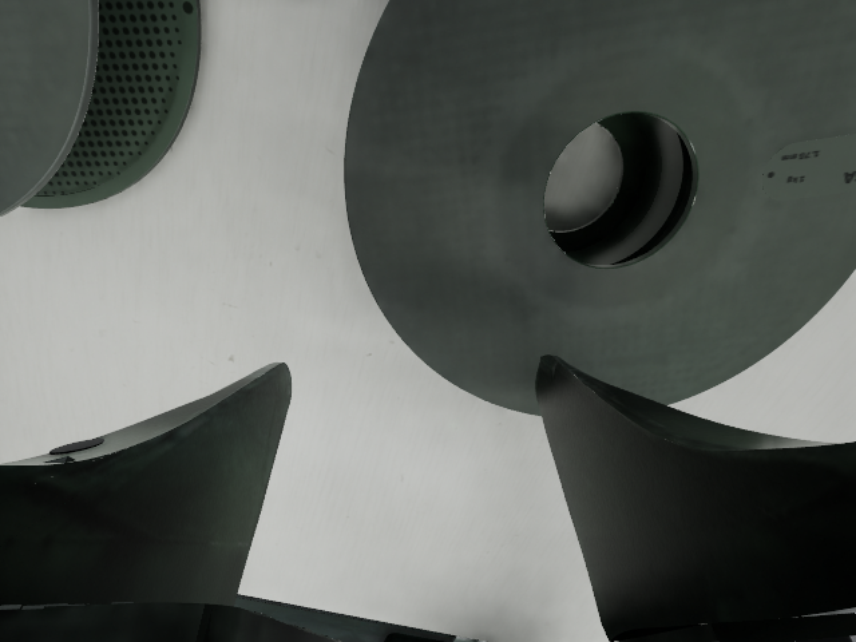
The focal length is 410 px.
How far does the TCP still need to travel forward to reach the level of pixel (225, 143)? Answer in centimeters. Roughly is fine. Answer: 12 cm more.
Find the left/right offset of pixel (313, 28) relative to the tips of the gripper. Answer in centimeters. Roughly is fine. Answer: It comes to 4 cm to the left.
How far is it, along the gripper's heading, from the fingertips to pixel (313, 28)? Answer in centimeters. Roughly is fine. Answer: Approximately 14 cm.
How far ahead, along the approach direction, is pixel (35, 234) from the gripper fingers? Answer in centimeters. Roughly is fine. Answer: Still 10 cm.
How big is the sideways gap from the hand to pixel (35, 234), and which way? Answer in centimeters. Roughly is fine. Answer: That's 21 cm to the left.
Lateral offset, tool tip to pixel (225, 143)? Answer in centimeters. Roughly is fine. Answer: Close to 9 cm to the left.
